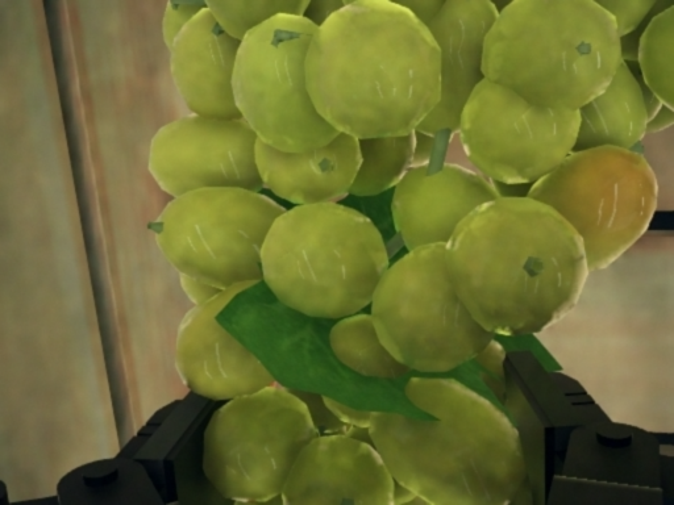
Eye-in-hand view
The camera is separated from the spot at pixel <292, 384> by 0.113 meters.
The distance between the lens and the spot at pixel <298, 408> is 0.136 meters.
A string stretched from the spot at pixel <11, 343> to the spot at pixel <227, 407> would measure 0.059 meters.
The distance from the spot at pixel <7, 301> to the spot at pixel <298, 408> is 0.069 meters.
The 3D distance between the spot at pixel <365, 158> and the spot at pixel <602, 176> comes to 0.044 meters.
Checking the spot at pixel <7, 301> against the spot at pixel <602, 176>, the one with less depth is the spot at pixel <602, 176>.
